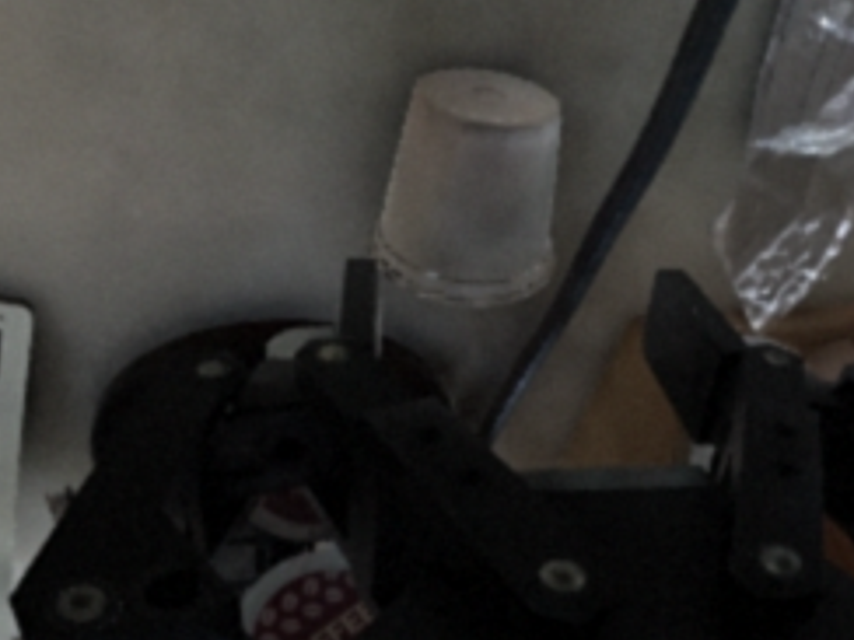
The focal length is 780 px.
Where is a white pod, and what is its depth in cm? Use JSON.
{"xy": [484, 250], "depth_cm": 18.2}
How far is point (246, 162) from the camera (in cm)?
20.8
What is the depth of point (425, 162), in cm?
17.6
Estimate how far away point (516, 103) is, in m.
0.179
